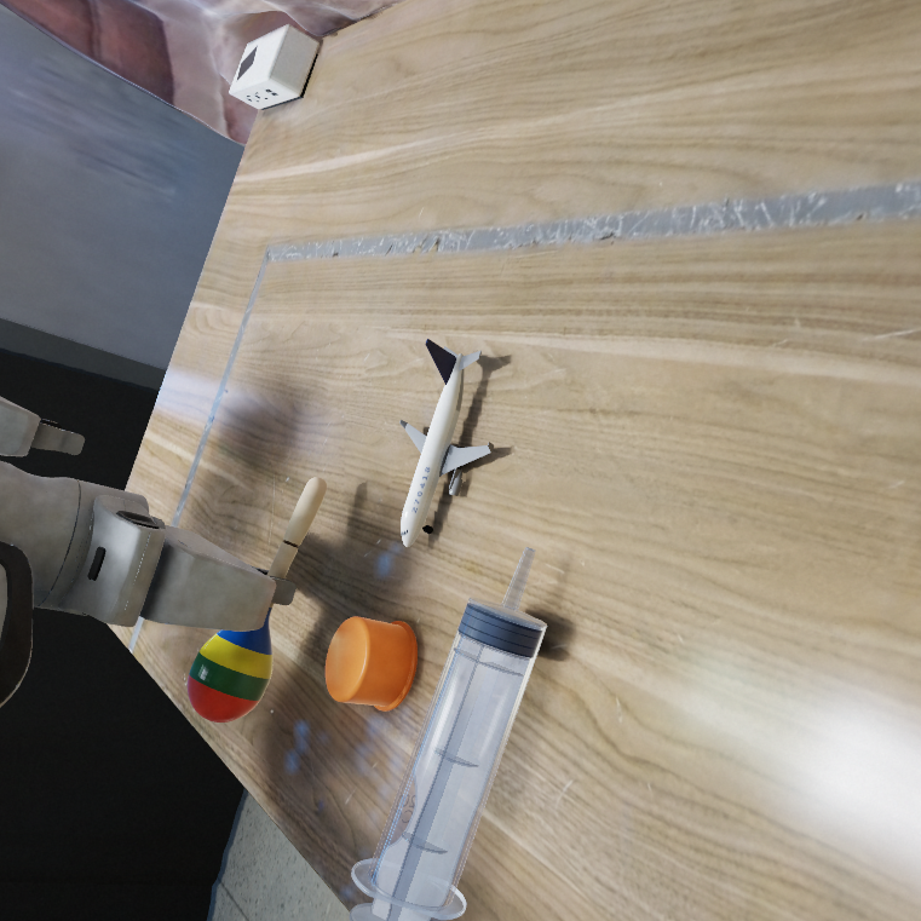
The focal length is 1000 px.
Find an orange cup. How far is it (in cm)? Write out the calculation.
Pixel: (384, 656)
Edges: (362, 704), (380, 621)
Apparent span = √((380 − 362)² + (704 − 621)²) = 85 px
Physical span ≈ 5.5 cm
Distance = focal length × physical span / apparent span = 1000 × 5.5 / 85 = 64.7 cm
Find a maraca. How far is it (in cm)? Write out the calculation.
Pixel: (245, 678)
Edges: (193, 661), (272, 663)
Apparent span = √((272 − 193)² + (663 − 661)²) = 79 px
Physical span ≈ 5.6 cm
Distance = focal length × physical span / apparent span = 1000 × 5.6 / 79 = 70.9 cm
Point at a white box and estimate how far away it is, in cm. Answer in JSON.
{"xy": [281, 69], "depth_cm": 116.6}
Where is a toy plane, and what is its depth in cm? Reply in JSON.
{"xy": [448, 407], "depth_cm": 69.4}
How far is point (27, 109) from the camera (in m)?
2.18
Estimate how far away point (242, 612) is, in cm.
65.6
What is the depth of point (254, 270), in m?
1.14
